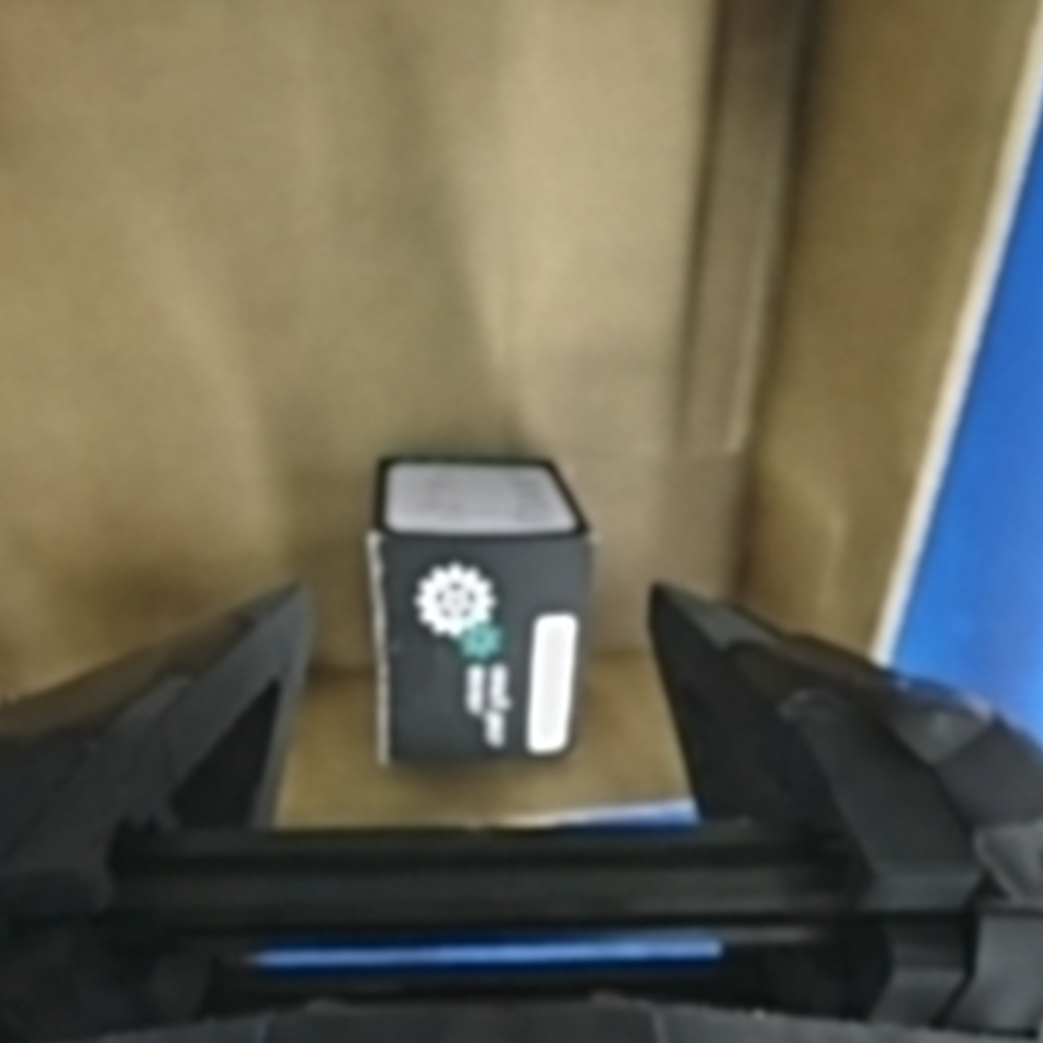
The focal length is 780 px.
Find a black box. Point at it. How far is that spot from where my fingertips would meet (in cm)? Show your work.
Where the fingertips would meet: pixel (477, 592), depth ≈ 16.4 cm
Black box: pixel (481, 691), depth ≈ 17.6 cm
Ahead = object depth − fingertip depth = 17.6 − 16.4 = 1.2 cm
Right of the fingertips ≈ -0.1 cm
Down from the fingertips ≈ 2.2 cm
Total distance = √(ahead² + right² + down²) = √(1.2² + (-0.1)² + 2.2²) = 2.5 cm
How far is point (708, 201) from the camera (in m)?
0.185
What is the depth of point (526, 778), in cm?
18.9
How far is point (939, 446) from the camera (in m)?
0.148
